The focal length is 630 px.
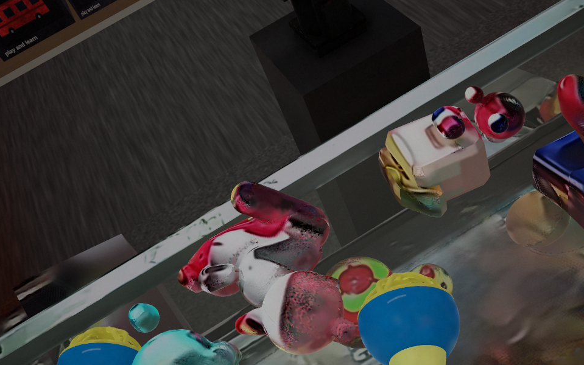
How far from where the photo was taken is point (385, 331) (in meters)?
0.38

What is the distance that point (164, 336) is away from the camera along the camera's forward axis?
13.80 inches

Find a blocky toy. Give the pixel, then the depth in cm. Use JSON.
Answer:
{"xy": [418, 177], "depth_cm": 45.7}

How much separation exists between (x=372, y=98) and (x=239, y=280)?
0.972 ft

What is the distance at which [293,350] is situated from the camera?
1.364 ft

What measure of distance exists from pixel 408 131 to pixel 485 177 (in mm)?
68

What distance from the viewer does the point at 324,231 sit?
0.47m

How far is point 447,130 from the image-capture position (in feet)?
1.44

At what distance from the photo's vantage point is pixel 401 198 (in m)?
0.48

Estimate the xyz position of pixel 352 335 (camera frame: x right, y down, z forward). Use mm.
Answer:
(39, 100, 414)

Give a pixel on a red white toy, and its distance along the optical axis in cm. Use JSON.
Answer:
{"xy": [248, 257], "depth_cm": 45.7}

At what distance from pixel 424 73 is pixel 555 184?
273 millimetres

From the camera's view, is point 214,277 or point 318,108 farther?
point 318,108

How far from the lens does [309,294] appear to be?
0.42 metres

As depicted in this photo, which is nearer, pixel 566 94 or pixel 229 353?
pixel 229 353

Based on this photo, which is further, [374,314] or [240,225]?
[240,225]

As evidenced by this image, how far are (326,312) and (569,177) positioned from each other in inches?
7.21

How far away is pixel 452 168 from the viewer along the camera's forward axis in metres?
0.46

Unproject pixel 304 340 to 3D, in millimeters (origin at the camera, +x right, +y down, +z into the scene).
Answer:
(8, 102, 409)
